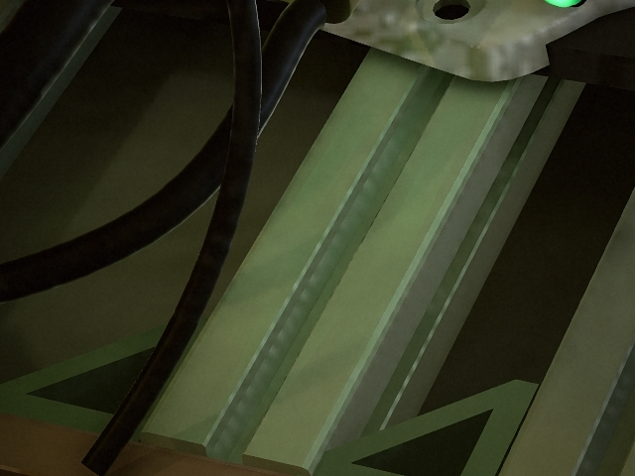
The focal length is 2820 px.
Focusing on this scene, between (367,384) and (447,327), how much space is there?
1.92 inches

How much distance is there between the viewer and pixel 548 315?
0.639 meters

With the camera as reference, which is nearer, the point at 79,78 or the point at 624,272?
the point at 624,272

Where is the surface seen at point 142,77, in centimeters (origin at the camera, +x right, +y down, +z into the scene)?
(-4.5, -4.1, 72.0)

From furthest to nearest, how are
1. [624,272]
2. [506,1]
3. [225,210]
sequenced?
1. [506,1]
2. [624,272]
3. [225,210]

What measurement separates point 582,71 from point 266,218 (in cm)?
8.7

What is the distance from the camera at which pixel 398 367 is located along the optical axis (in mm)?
612

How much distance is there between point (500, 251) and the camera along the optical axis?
65.5cm

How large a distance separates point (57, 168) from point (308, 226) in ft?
0.344

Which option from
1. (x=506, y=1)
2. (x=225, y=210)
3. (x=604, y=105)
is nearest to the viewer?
(x=225, y=210)

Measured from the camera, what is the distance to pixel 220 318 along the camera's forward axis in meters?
0.596

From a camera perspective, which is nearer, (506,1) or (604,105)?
(506,1)

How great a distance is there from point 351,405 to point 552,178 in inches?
4.66

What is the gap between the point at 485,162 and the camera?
0.632 m

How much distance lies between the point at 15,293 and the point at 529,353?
0.396 feet

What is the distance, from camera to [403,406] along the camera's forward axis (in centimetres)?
60.9

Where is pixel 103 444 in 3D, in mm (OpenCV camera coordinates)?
(-42, 41, 559)

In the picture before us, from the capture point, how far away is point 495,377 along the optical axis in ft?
2.057

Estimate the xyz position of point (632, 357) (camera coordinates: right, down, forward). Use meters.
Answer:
(0.065, 0.025, 0.578)

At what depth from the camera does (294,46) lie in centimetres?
59.9

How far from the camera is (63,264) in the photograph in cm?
58.1

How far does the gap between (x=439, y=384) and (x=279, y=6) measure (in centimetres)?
10.1

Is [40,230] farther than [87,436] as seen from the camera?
Yes
